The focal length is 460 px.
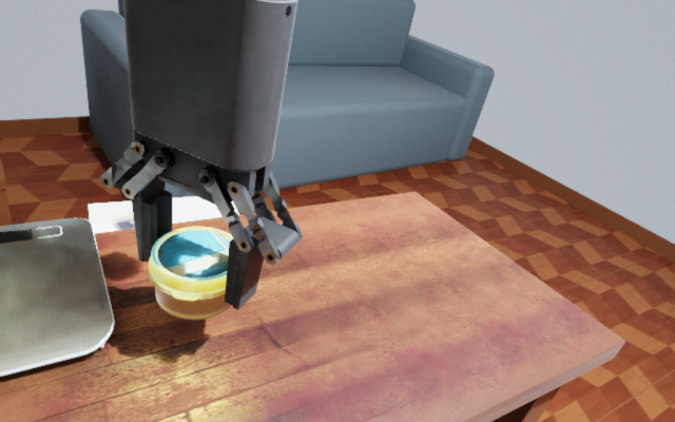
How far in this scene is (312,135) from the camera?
2.084 m

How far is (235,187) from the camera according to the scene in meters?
0.270

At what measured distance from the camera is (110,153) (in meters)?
1.989

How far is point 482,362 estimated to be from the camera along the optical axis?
1.340 ft

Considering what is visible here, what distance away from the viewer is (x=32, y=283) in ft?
1.194

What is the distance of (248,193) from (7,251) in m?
0.259

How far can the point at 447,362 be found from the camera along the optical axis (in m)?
0.401

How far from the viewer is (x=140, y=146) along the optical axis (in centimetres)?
28.9

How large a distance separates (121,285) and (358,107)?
1880mm

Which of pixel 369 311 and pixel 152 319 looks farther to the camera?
pixel 369 311

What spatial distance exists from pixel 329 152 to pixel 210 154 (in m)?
1.956

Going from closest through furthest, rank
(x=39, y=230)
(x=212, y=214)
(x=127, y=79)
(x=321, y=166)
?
(x=39, y=230)
(x=212, y=214)
(x=127, y=79)
(x=321, y=166)

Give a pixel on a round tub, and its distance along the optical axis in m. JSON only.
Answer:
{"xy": [197, 308], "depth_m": 0.324}

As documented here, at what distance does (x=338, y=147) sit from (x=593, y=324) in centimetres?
180.5

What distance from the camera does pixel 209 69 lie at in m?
0.237

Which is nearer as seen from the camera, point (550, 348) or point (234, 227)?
point (234, 227)

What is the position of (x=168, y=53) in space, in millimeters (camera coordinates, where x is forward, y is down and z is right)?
(244, -84, -91)

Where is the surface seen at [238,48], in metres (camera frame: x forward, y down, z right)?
(0.226, -0.081, -0.049)
